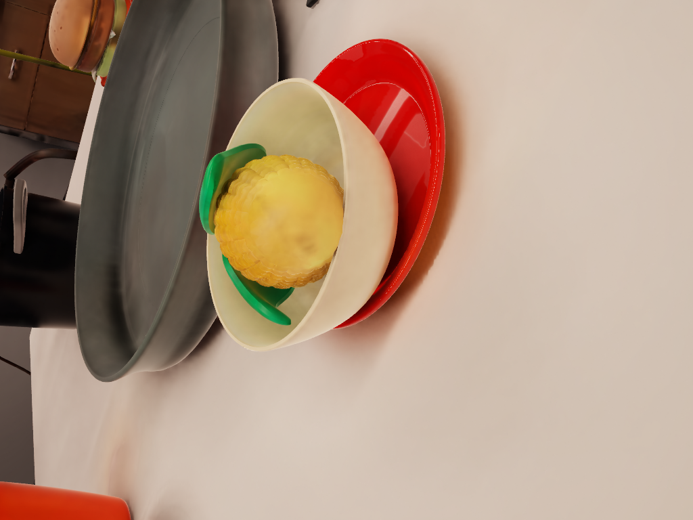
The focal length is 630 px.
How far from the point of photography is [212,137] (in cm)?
24.4

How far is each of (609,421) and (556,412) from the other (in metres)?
0.01

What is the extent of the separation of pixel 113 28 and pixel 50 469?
0.40m

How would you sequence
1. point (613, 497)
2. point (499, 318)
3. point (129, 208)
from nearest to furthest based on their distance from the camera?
point (613, 497) → point (499, 318) → point (129, 208)

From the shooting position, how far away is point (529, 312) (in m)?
0.15

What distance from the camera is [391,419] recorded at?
18.7 centimetres

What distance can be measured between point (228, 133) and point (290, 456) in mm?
127

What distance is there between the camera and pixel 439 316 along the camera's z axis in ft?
0.58

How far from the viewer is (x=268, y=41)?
27.1 centimetres

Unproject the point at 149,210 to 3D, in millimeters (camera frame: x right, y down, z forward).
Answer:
(-129, -33, 412)

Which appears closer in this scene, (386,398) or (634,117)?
(634,117)

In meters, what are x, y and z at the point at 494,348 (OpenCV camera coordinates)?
(0.037, 0.022, 0.158)

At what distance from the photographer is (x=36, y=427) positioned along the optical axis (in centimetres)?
68.4

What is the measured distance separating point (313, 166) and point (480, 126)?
0.05 meters

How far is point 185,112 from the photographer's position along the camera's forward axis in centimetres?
37.9

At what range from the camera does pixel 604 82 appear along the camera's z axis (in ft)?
0.47
